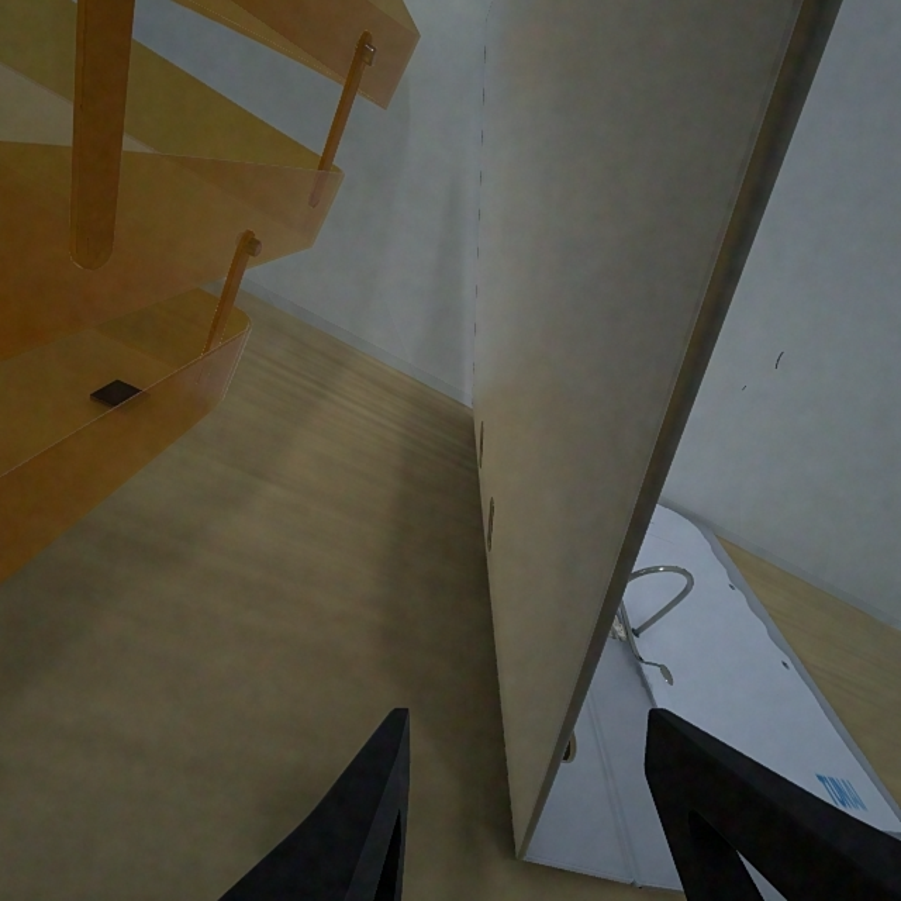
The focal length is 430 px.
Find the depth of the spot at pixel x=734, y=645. 365 millimeters.
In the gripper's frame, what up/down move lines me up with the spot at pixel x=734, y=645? Down: 155 millimeters.
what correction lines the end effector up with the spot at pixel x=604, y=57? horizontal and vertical Right: 10 millimeters, up: 118 millimeters.
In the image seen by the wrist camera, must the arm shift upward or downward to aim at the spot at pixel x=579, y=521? Up.
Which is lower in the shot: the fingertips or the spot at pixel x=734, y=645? The fingertips.
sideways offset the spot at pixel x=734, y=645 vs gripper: Right: 225 millimeters.
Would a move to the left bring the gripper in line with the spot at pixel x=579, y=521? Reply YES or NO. NO.
